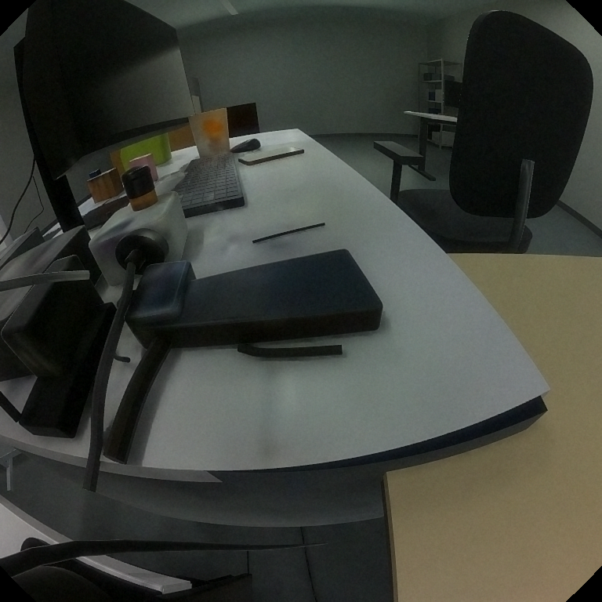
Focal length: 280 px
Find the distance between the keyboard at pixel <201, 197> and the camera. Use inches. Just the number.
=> 12.9
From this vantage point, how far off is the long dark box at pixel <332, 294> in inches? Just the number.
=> 5.7
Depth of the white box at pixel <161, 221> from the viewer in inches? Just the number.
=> 7.8
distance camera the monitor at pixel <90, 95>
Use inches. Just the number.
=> 8.6
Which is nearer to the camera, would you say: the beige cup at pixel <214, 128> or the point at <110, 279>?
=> point at <110, 279>
